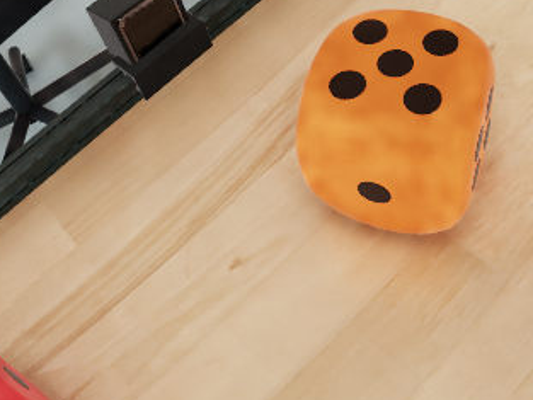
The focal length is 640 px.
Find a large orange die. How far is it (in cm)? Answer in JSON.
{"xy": [358, 130], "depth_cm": 25.2}
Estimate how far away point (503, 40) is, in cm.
35.2
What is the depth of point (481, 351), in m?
0.250
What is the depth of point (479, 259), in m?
0.277
